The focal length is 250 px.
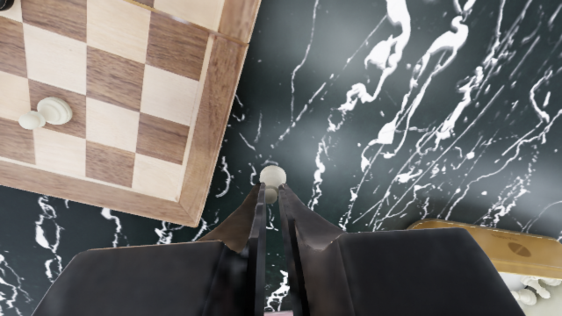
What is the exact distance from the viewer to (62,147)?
0.538ft

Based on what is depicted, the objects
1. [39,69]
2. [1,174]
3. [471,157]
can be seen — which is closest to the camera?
[39,69]

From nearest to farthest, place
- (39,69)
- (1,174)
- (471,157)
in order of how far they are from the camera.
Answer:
(39,69) → (1,174) → (471,157)

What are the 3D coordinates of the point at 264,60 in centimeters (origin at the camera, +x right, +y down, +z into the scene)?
(-1.1, -6.6, 17.1)

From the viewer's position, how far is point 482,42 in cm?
17.4

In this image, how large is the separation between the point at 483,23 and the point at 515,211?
188 mm

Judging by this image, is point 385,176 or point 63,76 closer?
point 63,76

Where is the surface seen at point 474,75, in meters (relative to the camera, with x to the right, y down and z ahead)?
(0.141, -0.060, 0.184)

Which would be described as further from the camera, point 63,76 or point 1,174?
point 1,174

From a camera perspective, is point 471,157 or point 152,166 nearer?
point 152,166

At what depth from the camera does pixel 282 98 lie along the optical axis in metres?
0.183

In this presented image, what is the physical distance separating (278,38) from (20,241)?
288 mm

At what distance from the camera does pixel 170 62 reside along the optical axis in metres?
0.144

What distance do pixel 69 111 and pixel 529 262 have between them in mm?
361

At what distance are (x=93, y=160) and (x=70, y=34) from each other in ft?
0.252

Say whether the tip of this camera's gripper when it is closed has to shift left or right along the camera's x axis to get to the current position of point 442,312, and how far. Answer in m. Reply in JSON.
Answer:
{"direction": "right", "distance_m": 0.025}

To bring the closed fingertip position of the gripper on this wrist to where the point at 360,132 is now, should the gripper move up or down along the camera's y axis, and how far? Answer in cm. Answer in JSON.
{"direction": "up", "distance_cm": 3.3}

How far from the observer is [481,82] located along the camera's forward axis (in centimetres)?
18.6

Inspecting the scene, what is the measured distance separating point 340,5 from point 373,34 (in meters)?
0.029

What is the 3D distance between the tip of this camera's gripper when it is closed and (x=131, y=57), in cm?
10.4

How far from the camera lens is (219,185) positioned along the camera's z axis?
21.4 cm

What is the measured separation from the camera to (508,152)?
0.216m

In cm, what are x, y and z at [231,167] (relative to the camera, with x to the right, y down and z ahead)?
(-4.1, 0.8, 20.7)

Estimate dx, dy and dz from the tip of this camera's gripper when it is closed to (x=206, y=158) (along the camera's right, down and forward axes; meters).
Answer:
(-0.045, -0.013, 0.032)

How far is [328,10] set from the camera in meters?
0.160

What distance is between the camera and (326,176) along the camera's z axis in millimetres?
216

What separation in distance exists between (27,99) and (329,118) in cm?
19.1
